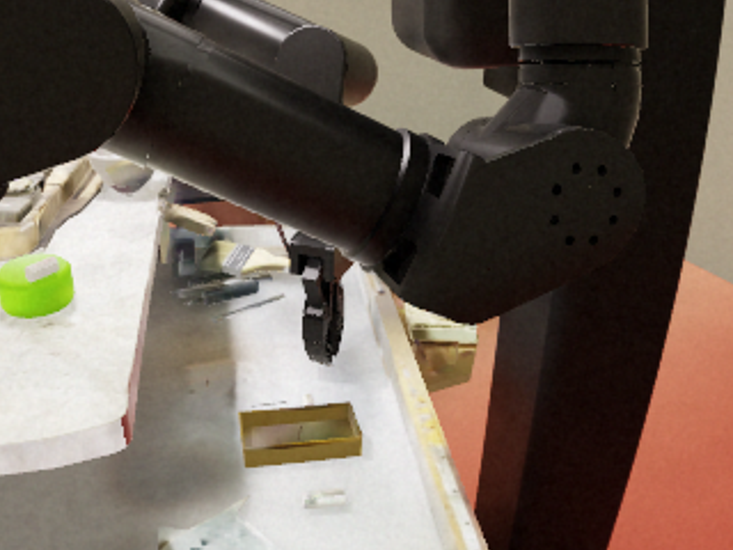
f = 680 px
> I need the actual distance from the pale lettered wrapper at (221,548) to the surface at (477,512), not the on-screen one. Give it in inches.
approx. 20.1 inches
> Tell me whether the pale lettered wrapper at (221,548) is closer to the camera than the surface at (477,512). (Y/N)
Y
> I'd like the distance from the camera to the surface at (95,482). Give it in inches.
approx. 24.7 inches
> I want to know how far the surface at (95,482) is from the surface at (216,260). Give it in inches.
approx. 19.3 inches
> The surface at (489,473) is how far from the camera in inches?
approx. 35.8 inches
